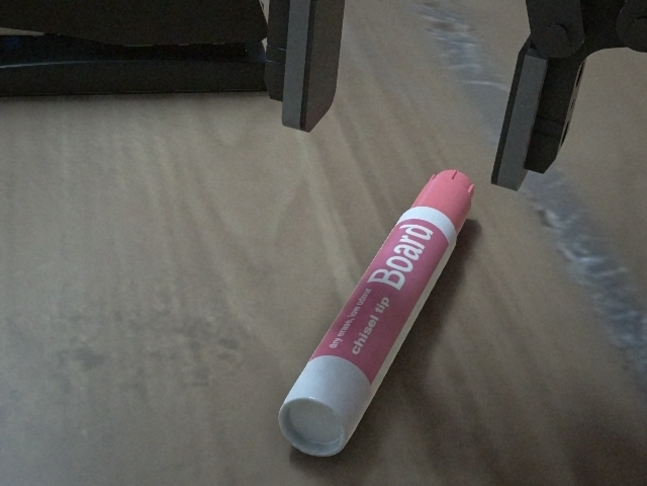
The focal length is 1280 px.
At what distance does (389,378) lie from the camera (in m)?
0.338

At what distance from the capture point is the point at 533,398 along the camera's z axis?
336 mm

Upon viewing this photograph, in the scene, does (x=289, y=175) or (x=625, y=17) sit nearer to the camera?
(x=625, y=17)

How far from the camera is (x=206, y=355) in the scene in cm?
34.0

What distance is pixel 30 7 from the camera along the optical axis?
43.0cm

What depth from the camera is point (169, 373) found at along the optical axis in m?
0.333

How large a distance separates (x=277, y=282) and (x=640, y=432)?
0.358 ft

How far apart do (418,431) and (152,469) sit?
0.067m

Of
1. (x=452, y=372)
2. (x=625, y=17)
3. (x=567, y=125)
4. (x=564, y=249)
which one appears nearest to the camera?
(x=625, y=17)

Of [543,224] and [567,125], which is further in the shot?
[543,224]

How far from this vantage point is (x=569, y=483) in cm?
31.1

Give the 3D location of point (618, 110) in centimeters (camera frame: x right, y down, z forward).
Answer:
(10.9, -4.9, 47.5)

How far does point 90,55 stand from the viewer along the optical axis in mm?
448

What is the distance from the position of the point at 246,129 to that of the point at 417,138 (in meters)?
0.059

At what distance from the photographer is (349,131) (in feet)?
1.464

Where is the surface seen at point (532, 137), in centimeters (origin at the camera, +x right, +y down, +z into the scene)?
(5.0, -2.5, 30.6)

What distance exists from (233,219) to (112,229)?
0.121 ft
